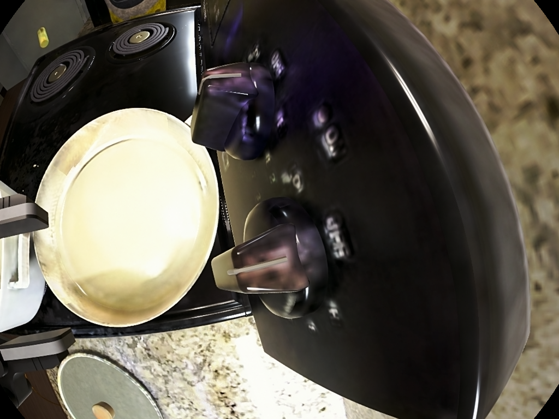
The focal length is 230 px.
The pan at (x=111, y=181) is farther from the camera than the range knob at (x=290, y=243) by 19.8 cm.
The surface at (x=94, y=171) sits 26.5 cm from the camera.
Depth-wise, of the surface at (x=189, y=93) and the surface at (x=491, y=76), the nearer is the surface at (x=491, y=76).
The camera sees the surface at (x=78, y=284) at a depth of 21.6 cm.
Measured from the camera, the surface at (x=58, y=277) is 19.4 cm away.
Of the two, the surface at (x=373, y=1) and the surface at (x=152, y=92), the farther is the surface at (x=152, y=92).
Measured point to point, the pan at (x=111, y=181) and the surface at (x=189, y=93) are 20.4 cm apart.
